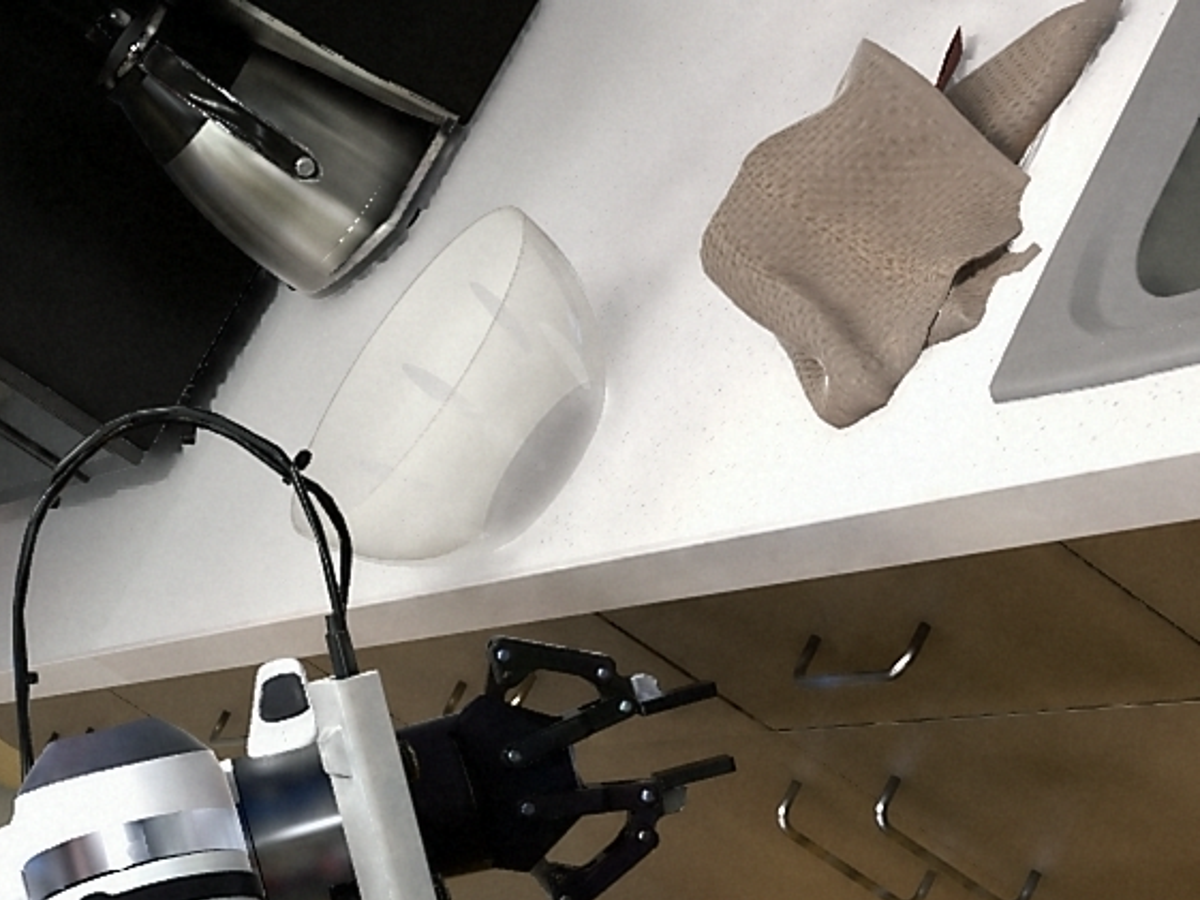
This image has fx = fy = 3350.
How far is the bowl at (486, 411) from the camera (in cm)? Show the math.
True size ~ 17.9 cm
Opposite edges: (357, 557), (573, 269)
Size in the image = sqrt((573 - 357)**2 + (557 - 269)**2) = 360 px
Depth = focal length * true size / size in the image = 3350 * 17.9 / 360 = 166.6 cm
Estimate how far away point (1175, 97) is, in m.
1.317
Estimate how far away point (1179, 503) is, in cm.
119.3
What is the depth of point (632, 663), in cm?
181.6
